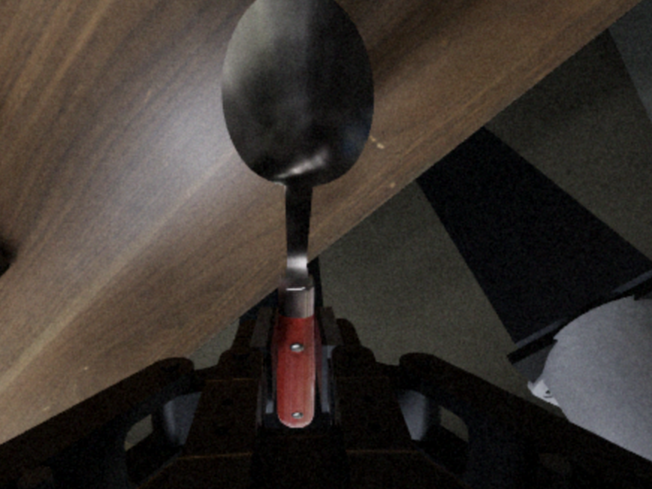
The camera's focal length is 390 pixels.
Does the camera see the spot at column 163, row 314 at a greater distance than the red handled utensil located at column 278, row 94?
Yes.
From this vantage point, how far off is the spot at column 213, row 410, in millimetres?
77 millimetres.
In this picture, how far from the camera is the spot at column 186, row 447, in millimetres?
67 millimetres.
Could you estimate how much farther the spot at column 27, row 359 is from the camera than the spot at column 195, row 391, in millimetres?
274 millimetres.
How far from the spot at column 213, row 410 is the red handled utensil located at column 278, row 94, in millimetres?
77 millimetres.
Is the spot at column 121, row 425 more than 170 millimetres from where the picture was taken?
No.
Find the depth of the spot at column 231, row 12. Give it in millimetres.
223 millimetres.
